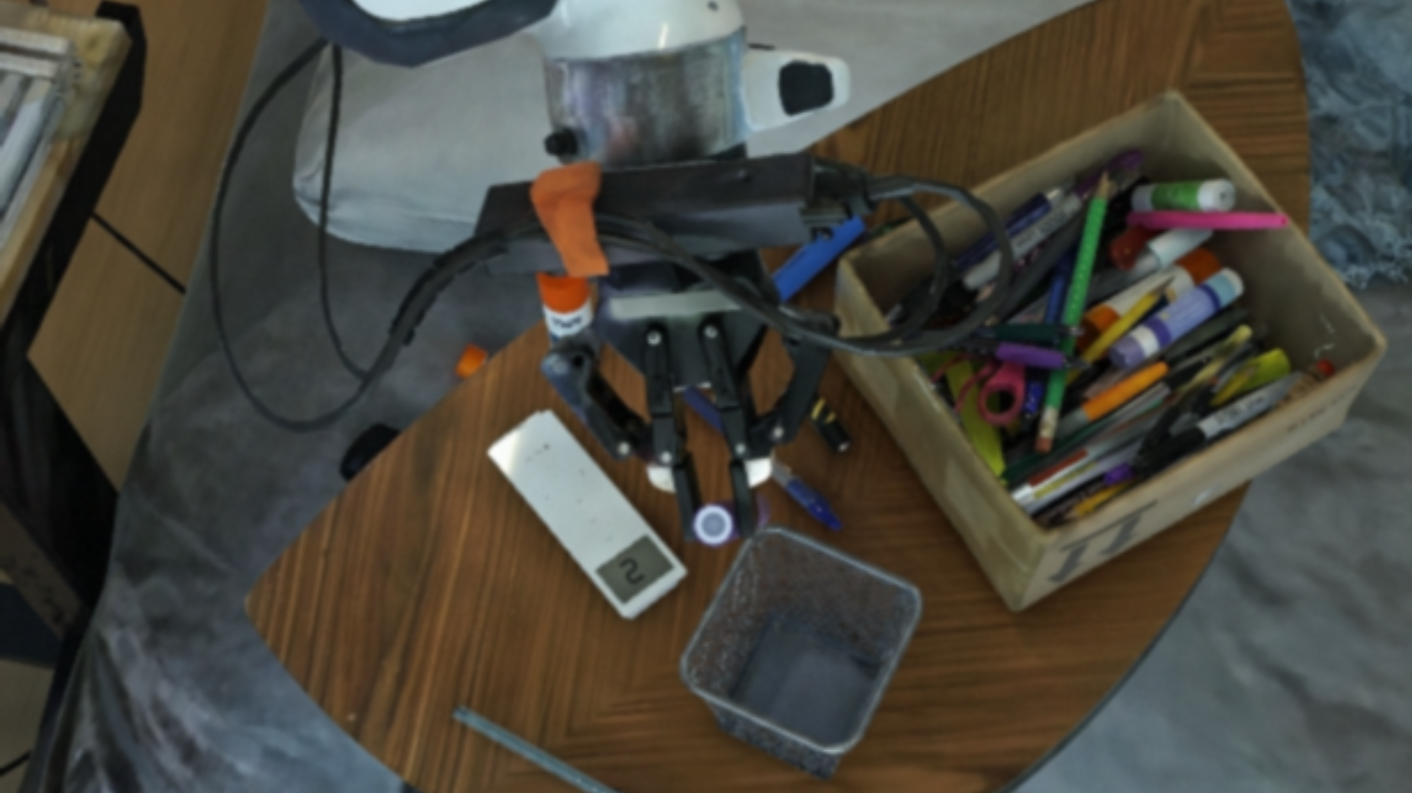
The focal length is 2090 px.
Find the distance between the white remote at (592, 539) and the camera. Report lengths in inches. No need to be exact. I'd say 46 inches.
How much jaw opening does the grey mesh pen cup at (785, 674) require in inches? No need to be exact. I'd put it at 4 inches.
Could a parallel gripper set to 0.8 inches close around the white remote at (592, 539)? Nope
